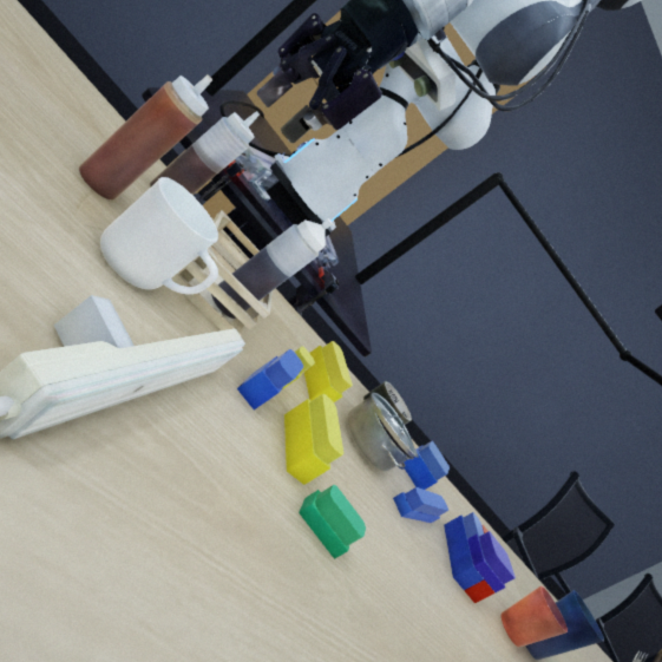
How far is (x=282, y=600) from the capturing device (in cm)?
41.4

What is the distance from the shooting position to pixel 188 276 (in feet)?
1.93

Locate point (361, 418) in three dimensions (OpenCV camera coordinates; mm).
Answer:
(47, 133, 761)

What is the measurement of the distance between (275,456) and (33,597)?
30.1cm

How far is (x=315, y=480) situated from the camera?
1.930 ft

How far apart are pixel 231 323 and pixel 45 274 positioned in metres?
0.23

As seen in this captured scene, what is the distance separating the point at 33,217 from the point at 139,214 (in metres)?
0.09

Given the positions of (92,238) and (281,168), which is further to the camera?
(281,168)

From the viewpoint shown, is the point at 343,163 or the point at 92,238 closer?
the point at 92,238

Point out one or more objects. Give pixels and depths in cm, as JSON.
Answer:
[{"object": "chair", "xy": [572, 487], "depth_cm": 201.3}, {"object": "white mug", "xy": [158, 255], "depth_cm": 49.4}, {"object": "white power strip", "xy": [58, 392], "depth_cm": 28.8}, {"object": "sauce bottle", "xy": [273, 271], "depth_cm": 61.8}, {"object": "orange cup", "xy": [545, 615], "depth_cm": 79.5}]

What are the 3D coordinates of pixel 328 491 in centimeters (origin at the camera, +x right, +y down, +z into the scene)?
(-0.2, 16.6, 51.8)

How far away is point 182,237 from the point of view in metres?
0.49

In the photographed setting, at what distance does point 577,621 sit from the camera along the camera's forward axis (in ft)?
2.71

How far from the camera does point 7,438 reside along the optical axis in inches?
11.88

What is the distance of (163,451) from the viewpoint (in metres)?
0.41

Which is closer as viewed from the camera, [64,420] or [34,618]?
[34,618]

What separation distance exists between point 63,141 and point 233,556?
0.48 meters

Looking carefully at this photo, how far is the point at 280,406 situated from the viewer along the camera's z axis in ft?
2.06
